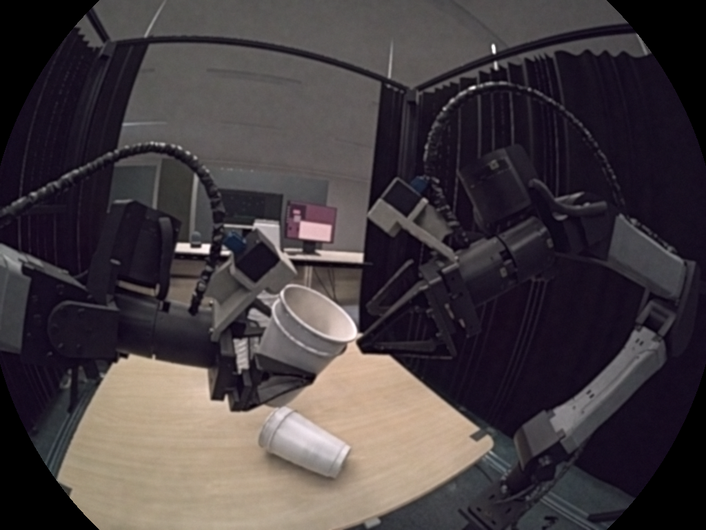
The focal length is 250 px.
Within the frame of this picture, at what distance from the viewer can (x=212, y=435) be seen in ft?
1.083

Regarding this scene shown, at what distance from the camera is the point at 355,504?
0.821 feet

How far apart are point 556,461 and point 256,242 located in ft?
1.436

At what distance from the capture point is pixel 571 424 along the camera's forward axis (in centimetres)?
19.1

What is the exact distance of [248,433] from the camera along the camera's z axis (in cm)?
36.3

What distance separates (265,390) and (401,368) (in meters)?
0.538

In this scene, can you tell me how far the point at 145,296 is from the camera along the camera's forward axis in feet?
0.536

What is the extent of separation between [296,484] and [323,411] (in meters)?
0.191

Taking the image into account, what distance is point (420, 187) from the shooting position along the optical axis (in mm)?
218

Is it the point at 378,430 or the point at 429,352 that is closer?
the point at 429,352

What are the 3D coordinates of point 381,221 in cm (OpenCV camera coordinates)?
(2.5, -3.8, 21.7)

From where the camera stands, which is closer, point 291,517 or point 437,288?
point 437,288

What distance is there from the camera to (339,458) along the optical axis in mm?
291

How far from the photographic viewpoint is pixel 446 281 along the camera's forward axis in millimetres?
185

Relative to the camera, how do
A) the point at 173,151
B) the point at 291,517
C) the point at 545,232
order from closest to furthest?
the point at 173,151 < the point at 545,232 < the point at 291,517

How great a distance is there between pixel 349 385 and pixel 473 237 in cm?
96.3

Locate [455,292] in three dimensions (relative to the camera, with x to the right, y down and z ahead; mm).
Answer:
(79, 22, 184)

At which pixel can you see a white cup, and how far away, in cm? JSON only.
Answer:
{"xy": [322, 452], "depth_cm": 29.4}
